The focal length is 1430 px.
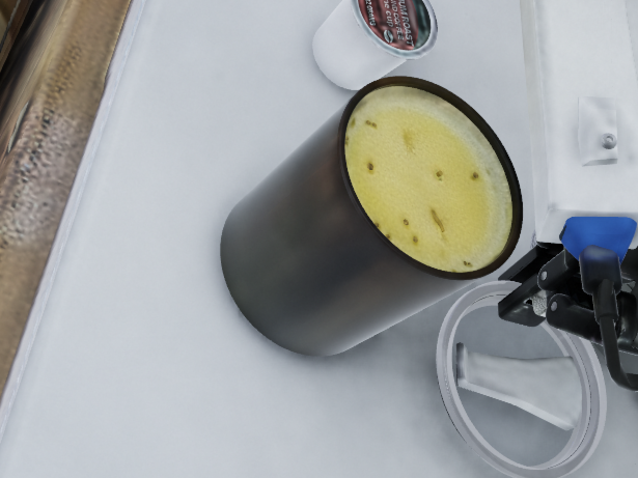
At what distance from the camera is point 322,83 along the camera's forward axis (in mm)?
689

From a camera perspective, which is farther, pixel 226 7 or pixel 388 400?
pixel 226 7

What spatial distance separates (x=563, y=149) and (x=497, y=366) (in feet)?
0.626

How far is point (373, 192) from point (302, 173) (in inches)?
1.24

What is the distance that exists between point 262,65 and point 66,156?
0.335ft

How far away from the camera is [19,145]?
63.0 cm

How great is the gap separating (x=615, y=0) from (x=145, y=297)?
0.734 ft

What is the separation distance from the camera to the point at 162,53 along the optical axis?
644 mm

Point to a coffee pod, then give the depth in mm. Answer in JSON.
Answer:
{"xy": [383, 16], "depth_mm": 662}

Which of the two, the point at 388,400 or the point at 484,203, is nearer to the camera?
the point at 484,203

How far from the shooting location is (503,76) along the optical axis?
2.497 ft

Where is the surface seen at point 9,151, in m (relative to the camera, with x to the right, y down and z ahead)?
(-0.135, -0.038, 0.632)

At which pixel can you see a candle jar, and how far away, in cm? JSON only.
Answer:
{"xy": [437, 180], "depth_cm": 56.8}

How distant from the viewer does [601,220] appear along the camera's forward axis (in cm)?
45.7

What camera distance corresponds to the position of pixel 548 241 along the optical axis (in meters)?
0.470

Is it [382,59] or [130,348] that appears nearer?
[130,348]

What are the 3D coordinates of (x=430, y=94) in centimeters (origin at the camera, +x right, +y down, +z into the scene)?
(4.5, -5.9, 58.2)

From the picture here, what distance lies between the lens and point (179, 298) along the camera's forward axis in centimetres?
59.7

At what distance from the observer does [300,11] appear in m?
0.700
